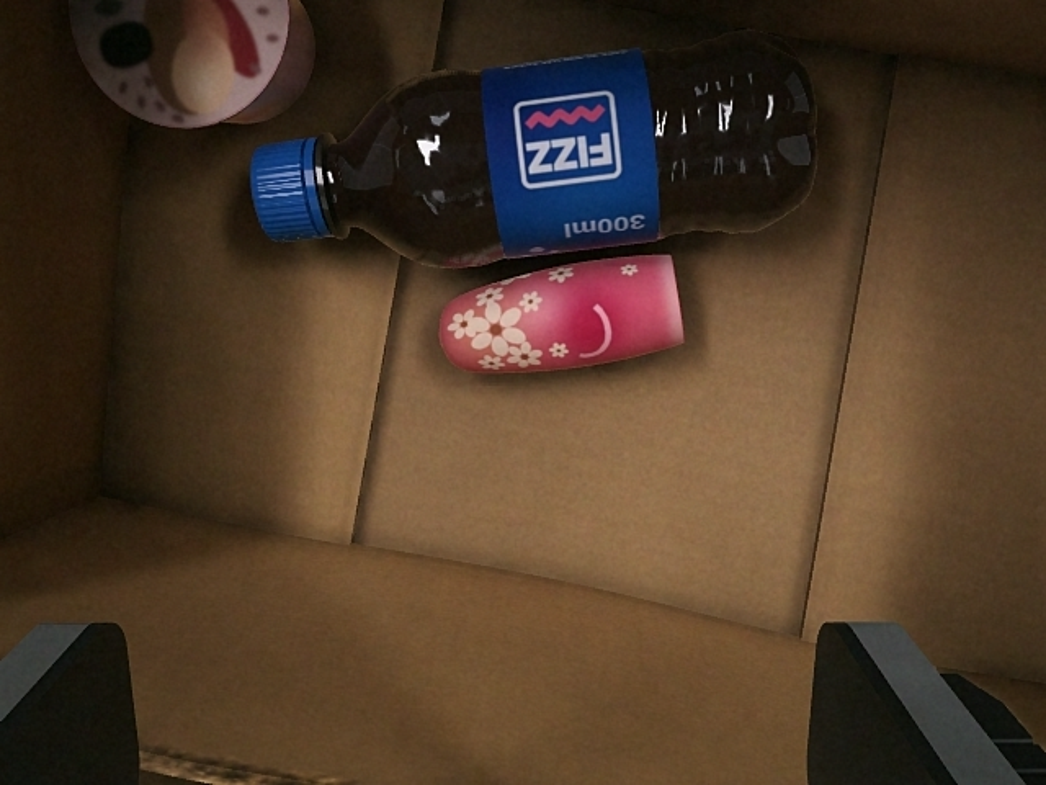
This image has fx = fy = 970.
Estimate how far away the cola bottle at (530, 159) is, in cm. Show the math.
Physical size ≈ 14.2 cm
Edge pixels: (317, 188), (815, 121)
Size in the image = √((815 − 317)² + (188 − 121)²) = 502 px
Distance from the camera = focal length × physical size ÷ size in the image = 970 × 14.2 ÷ 502 = 27.4 cm
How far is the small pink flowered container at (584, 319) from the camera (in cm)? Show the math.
Physical size ≈ 7.5 cm
Edge pixels: (439, 337), (678, 299)
Size in the image = √((678 − 439)² + (337 − 299)²) = 242 px
Distance from the camera = focal length × physical size ÷ size in the image = 970 × 7.5 ÷ 242 = 30.1 cm
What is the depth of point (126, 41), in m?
0.267
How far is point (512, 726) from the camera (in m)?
0.219
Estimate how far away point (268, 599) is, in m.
0.273
